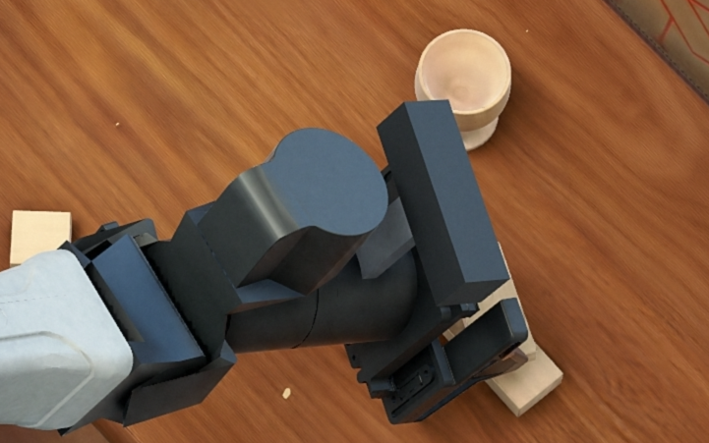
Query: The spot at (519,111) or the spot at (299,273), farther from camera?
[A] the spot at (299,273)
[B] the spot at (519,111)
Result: B
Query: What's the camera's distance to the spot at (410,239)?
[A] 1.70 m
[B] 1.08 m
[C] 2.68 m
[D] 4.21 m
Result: A
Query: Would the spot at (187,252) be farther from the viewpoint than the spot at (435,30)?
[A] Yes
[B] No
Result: B
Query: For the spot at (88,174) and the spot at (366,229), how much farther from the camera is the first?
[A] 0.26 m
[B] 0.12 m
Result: A
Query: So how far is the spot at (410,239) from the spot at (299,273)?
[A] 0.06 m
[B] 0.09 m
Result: A
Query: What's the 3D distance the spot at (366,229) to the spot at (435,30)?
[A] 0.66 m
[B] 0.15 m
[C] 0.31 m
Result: C
